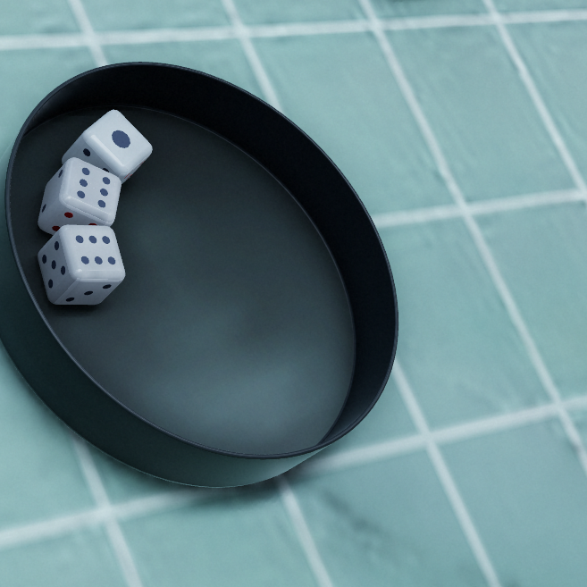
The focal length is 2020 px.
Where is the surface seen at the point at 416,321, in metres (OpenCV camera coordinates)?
(0.025, 0.006, 0.413)

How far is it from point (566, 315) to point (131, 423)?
130 millimetres

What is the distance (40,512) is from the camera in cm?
34.2

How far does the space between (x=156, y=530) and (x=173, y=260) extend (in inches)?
2.17

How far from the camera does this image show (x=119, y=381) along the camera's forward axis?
0.36m

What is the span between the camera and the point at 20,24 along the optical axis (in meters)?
0.39

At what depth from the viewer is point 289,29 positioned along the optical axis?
1.427 ft

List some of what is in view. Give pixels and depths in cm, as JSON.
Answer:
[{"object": "white die", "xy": [88, 263], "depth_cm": 35.4}]

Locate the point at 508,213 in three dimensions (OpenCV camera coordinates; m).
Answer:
(0.047, -0.017, 0.445)

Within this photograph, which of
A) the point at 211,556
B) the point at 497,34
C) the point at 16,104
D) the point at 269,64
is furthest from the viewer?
the point at 497,34

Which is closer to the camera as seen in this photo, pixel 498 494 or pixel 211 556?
pixel 211 556

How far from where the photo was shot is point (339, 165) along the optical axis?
16.64 inches

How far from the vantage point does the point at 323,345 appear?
1.283 feet

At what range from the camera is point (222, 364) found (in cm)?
37.5

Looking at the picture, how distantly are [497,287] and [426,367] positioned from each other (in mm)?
33

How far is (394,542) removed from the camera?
0.38 metres

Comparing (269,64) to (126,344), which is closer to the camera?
(126,344)

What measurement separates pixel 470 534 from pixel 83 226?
99 millimetres
